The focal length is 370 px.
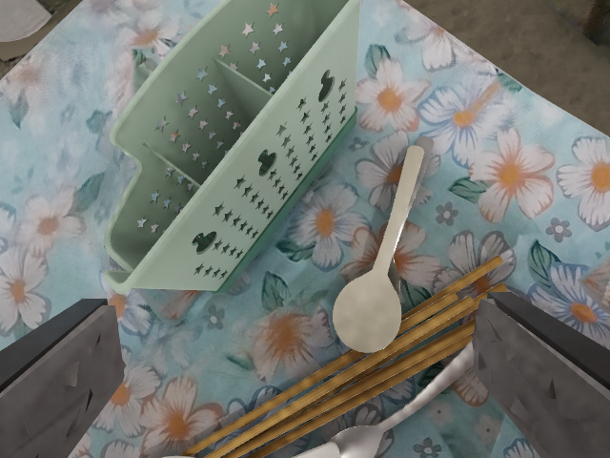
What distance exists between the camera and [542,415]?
0.05 metres

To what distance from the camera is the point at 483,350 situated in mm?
65

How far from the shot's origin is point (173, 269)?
20.5cm

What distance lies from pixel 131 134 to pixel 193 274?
8.9 cm

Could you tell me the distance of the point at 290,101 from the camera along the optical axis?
0.20 m

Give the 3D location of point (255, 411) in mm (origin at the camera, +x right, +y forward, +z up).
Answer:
(-38, 283, -140)

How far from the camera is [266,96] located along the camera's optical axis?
0.699 ft

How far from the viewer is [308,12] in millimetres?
235

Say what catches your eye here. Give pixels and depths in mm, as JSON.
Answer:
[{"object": "chopstick", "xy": [364, 394], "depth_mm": 282}, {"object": "steel spoon", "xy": [345, 440], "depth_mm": 279}, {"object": "mint green utensil holder", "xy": [217, 231], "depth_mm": 223}, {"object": "beige spoon", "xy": [371, 311], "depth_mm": 285}]

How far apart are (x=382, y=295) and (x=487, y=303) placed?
0.735 feet

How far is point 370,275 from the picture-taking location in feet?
0.93

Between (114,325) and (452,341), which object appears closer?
(114,325)

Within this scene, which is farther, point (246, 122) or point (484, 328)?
point (246, 122)

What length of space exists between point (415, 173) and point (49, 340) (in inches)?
11.06

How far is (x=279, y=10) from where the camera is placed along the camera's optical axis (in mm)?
226

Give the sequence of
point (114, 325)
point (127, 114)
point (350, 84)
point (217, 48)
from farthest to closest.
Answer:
point (350, 84) → point (217, 48) → point (127, 114) → point (114, 325)

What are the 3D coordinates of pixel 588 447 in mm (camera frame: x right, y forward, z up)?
(32, 42, -25)

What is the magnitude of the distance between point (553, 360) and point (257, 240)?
25.7cm
